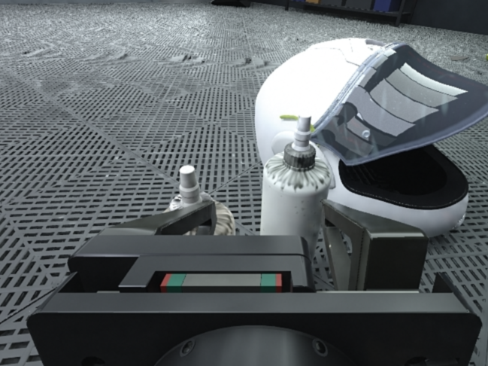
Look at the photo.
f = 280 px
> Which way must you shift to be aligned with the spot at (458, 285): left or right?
From what I can see, right.
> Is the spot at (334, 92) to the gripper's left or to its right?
Hmm, right.
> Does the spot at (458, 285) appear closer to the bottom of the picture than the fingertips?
Yes.
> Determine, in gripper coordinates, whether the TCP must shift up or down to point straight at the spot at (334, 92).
Move up.
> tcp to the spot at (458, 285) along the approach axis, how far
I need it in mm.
132 mm.
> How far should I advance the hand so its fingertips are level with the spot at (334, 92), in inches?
Roughly 8.0 in ahead of the tips.
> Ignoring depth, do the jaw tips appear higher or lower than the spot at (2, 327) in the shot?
The jaw tips are higher in the shot.
